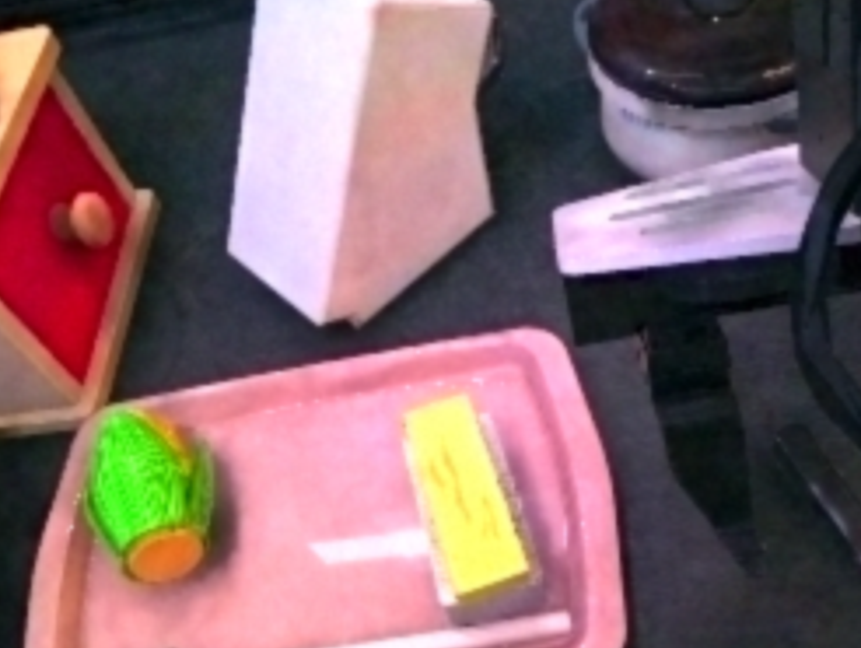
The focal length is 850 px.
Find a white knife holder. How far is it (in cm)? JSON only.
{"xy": [344, 64], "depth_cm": 31.4}
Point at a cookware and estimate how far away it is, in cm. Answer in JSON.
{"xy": [708, 47], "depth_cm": 35.1}
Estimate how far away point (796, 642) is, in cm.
27.9
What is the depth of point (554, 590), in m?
0.301
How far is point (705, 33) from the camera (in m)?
0.356
